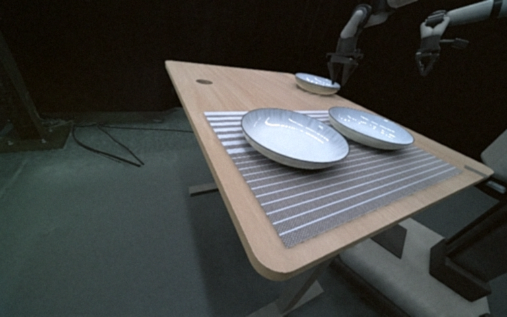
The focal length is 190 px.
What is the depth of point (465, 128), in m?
1.75
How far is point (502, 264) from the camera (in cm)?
58.1
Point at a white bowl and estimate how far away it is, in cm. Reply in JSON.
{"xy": [300, 137], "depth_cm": 35.0}
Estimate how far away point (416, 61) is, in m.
0.77
